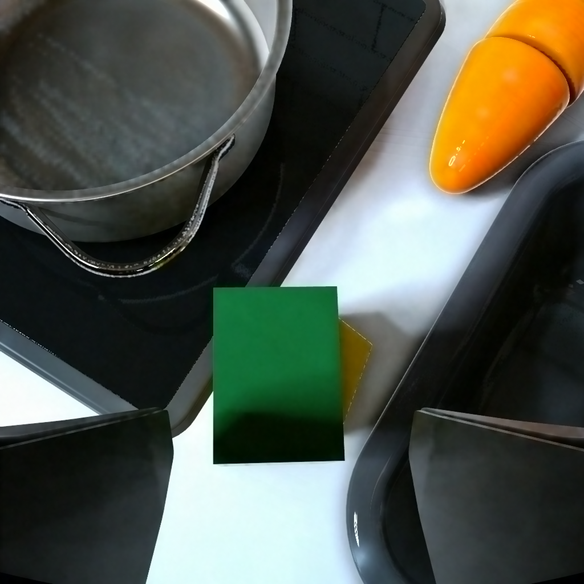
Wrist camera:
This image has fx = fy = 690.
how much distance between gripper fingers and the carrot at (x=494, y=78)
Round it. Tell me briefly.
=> That's about 0.14m.
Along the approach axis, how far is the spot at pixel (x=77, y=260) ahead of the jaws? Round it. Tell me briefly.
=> 0.07m along the approach axis.
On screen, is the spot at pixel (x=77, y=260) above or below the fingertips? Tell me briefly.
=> In the frame, the spot at pixel (x=77, y=260) is above the fingertips.
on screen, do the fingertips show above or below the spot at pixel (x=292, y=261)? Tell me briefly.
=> In the picture, the fingertips are below the spot at pixel (x=292, y=261).
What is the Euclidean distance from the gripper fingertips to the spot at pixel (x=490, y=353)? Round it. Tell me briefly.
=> About 0.17m straight-line.
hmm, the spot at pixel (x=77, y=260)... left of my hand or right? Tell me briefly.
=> I'd say left.
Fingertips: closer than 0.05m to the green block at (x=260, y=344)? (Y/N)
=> Y
